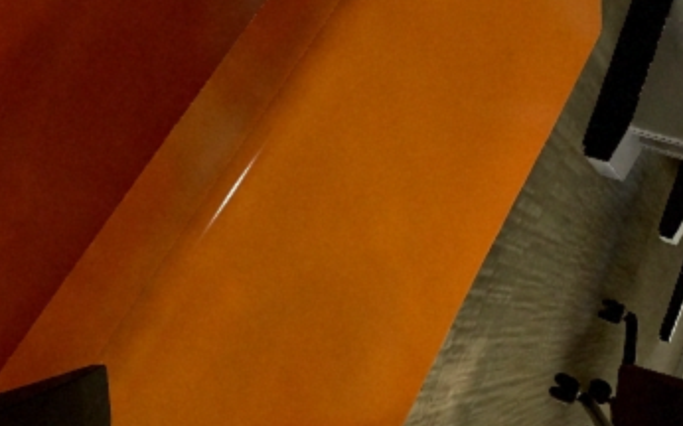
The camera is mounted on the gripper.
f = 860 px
Q: What distance separates pixel (50, 365) from the camera (cm)? Roughly is fine. Tell me briefly.
A: Along the camera's viewing axis, pixel (50, 365) is 22 cm out.
Q: What distance separates pixel (34, 354) from the camera (cm)? Roughly is fine. Tell me briefly.
A: Along the camera's viewing axis, pixel (34, 354) is 22 cm out.
Q: What distance separates pixel (581, 186) from the camera (cm)? Roughly is fine. Tell me briefly.
A: Along the camera's viewing axis, pixel (581, 186) is 148 cm out.
Q: What distance separates pixel (583, 202) from the camera (cm)? Roughly is fine. Tell me briefly.
A: Along the camera's viewing axis, pixel (583, 202) is 154 cm out.
Q: What distance separates pixel (137, 217) from the camera (cm)? Roughly is fine. Tell me briefly.
A: Along the camera's viewing axis, pixel (137, 217) is 23 cm out.
Q: What distance separates pixel (376, 377) from the camera (cm)? Roughly is fine. Tell me briefly.
A: Along the camera's viewing axis, pixel (376, 377) is 40 cm out.
Q: distance from camera to pixel (62, 235) (cm)? Roughly is fine. Tell me briefly.
A: The distance between the lens and pixel (62, 235) is 24 cm.
